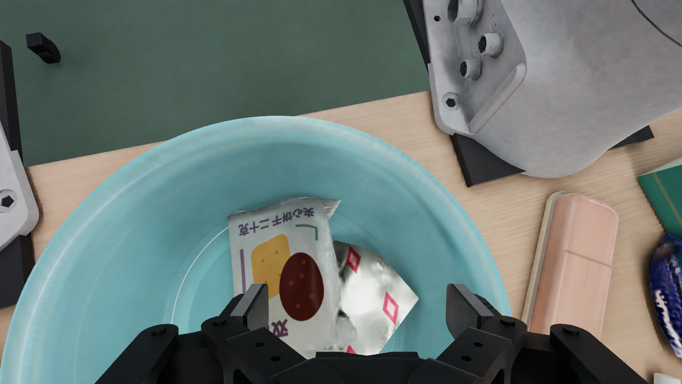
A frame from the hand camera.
Q: Say the depth of the point at (66, 210). I need it in inches.
A: 10.3
Q: Compute the depth of the point at (13, 222) in camera coordinates. I need it in inches.
A: 9.5
Q: What's the length of the vector from the point at (332, 181) to the point at (13, 222), in inches?
A: 8.8
Q: distance camera the point at (619, 329)
I need it in inches.
A: 10.9
Q: Need depth of the point at (556, 44) from the camera. I need it in inches.
A: 7.9
Q: Kindly provide the distance between the point at (619, 329) and the point at (15, 151). I need it in inches.
A: 19.0
Q: what's the real distance the point at (155, 334) to the point at (66, 210)
I need it in inches.
A: 8.3
